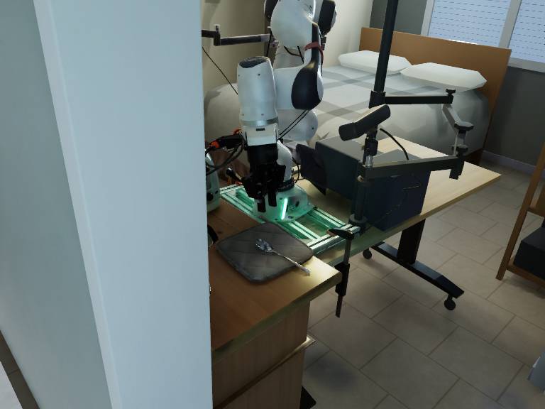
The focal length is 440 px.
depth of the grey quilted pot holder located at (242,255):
115.2 cm
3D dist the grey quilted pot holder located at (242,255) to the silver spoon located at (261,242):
6.9 cm
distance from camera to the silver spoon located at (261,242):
119.1 cm
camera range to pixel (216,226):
128.7 cm
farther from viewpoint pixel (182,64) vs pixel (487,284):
Pixel (487,284)
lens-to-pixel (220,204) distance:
139.9 cm
